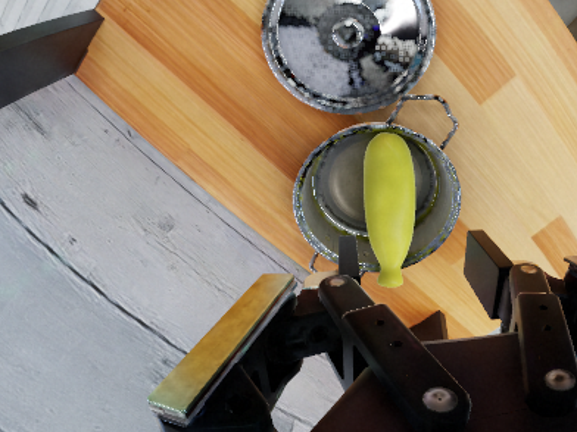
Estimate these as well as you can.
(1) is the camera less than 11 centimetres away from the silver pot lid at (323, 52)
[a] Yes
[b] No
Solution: b
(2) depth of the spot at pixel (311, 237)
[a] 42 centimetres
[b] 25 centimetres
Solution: b
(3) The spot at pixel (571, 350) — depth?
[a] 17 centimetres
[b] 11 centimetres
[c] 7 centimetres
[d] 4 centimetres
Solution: c
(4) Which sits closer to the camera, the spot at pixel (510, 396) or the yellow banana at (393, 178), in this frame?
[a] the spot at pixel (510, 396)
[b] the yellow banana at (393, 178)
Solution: a
